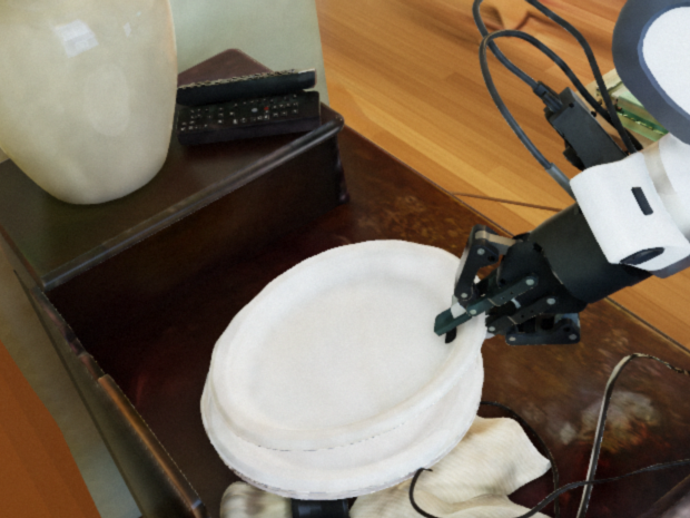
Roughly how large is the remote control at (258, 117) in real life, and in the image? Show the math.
True size ≈ 15.9 cm
Edges: (176, 128), (320, 109)
Apparent size = √((320 - 176)² + (128 - 109)²) = 145 px
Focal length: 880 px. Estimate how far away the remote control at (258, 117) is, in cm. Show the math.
Depth = focal length × true size / apparent size = 880 × 15.9 / 145 = 96.5 cm
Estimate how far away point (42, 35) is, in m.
0.75
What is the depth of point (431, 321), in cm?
77.8
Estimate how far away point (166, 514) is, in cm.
107.5
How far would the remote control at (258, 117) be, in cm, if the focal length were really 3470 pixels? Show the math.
Depth = focal length × true size / apparent size = 3470 × 15.9 / 145 = 380.5 cm
